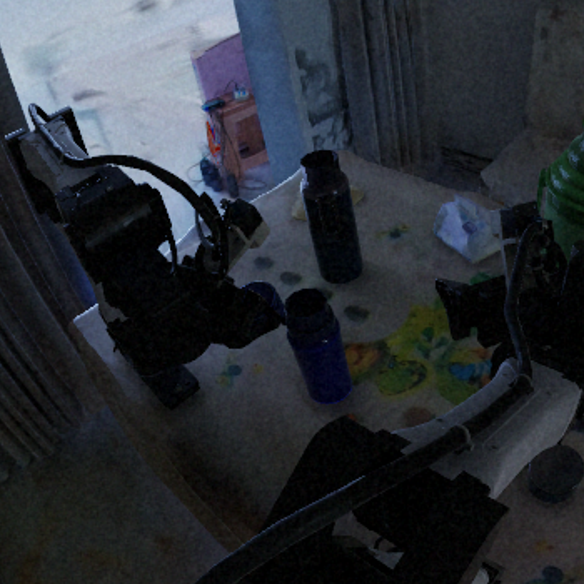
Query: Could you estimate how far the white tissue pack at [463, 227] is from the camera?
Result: approx. 91.9 cm
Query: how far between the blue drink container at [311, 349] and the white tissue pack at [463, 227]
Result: approx. 41.1 cm
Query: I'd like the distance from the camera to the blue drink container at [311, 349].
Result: approx. 69.7 cm
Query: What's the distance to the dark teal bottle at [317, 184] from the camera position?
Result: approx. 84.2 cm
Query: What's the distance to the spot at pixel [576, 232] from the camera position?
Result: approx. 55.5 cm
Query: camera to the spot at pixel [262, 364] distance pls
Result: approx. 87.1 cm
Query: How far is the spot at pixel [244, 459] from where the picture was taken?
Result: approx. 74.3 cm
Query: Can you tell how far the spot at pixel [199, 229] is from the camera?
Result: approx. 50.7 cm
